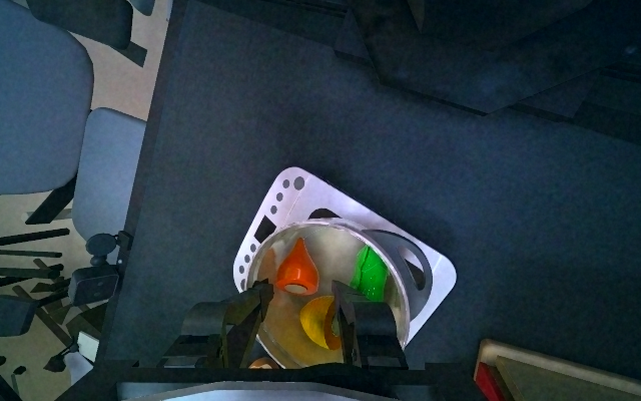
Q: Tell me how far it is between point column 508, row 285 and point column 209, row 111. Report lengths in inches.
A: 14.0 in
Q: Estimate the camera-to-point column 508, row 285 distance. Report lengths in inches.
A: 7.7 in
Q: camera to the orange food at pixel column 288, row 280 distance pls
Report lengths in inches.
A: 7.2 in
